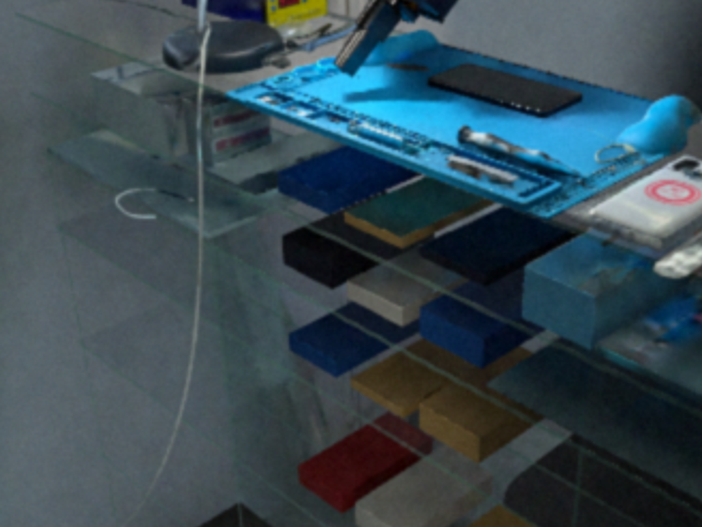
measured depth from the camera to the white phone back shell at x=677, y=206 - 88.0 cm.
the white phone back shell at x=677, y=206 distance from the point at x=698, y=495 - 24.8 cm.
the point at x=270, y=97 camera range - 117.0 cm.
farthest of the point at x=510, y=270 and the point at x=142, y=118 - The point at x=142, y=118.
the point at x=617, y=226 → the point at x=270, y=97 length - 46.0 cm.
